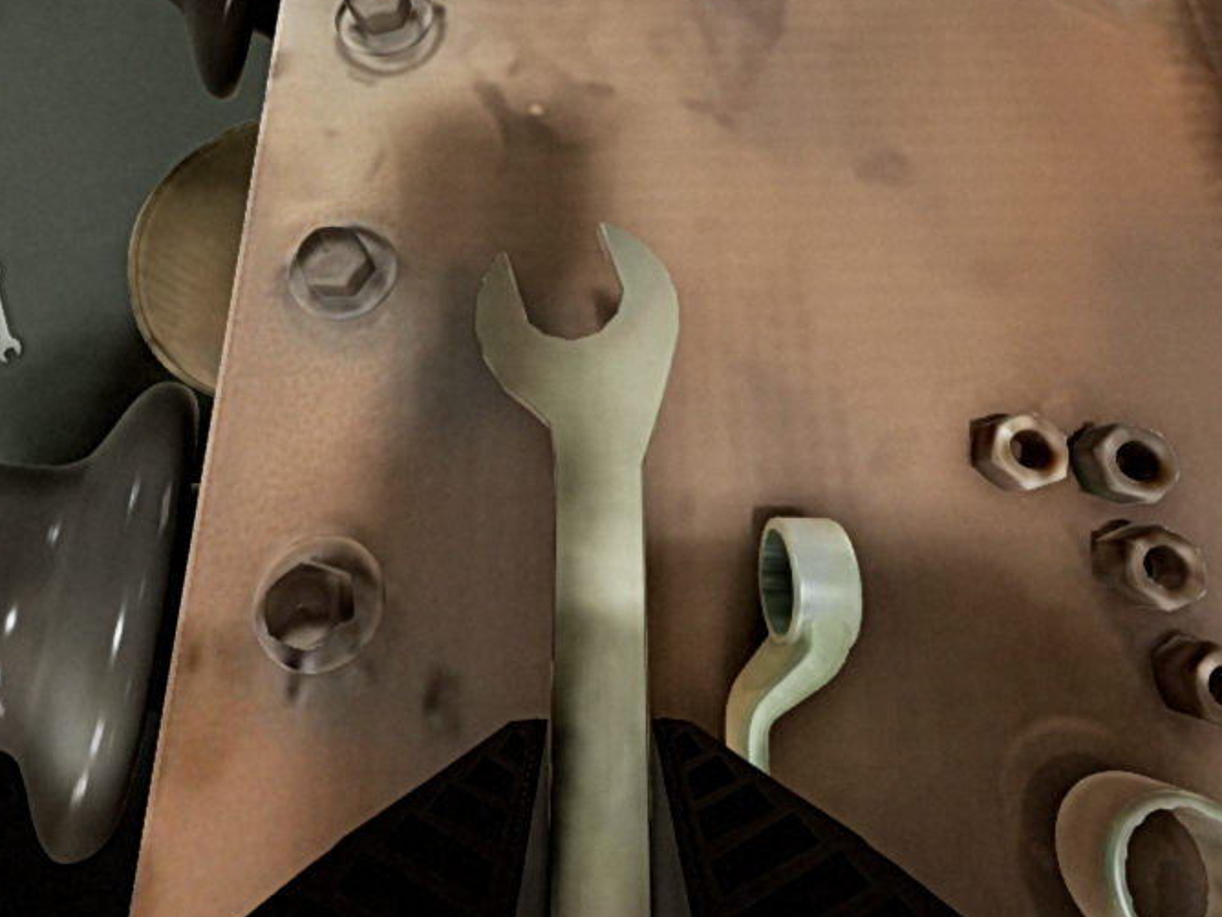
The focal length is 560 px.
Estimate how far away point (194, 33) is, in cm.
21.4
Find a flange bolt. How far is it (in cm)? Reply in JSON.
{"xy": [344, 253], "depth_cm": 12.1}
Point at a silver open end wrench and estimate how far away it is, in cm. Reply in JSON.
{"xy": [595, 771], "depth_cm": 6.4}
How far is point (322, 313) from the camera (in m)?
0.12
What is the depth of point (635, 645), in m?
0.07
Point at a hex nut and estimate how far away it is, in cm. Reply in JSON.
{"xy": [1186, 577], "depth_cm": 10.3}
